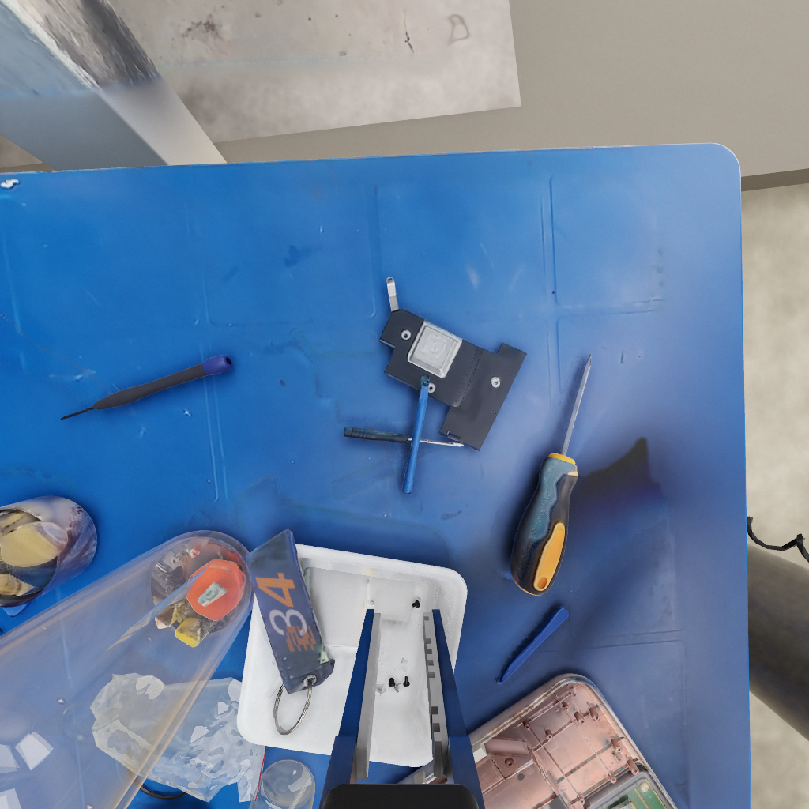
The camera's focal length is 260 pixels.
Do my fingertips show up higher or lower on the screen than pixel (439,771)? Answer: higher
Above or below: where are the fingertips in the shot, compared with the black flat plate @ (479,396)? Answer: below
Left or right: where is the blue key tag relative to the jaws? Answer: left
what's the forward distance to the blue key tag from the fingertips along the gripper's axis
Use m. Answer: 0.041
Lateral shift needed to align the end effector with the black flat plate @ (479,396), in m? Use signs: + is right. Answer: 0.051
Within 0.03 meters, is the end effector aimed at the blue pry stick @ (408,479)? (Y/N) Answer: N
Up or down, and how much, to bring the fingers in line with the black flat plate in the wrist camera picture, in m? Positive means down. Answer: -0.099
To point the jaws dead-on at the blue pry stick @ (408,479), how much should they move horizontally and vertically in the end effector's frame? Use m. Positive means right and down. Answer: [0.003, -0.045]
